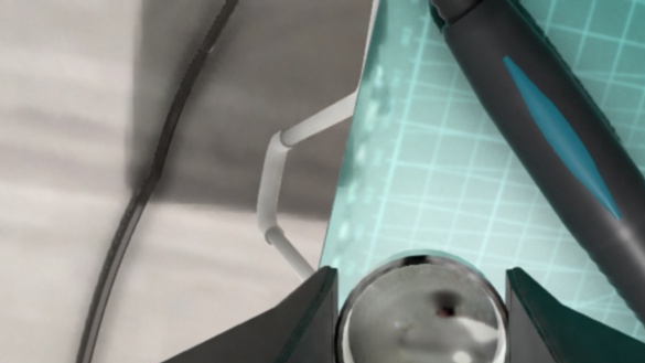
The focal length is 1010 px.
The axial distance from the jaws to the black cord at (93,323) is 29.7 centimetres.
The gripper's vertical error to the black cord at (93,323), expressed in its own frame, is 8.5 centimetres down.
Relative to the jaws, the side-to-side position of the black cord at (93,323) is 16.1 centimetres to the left.
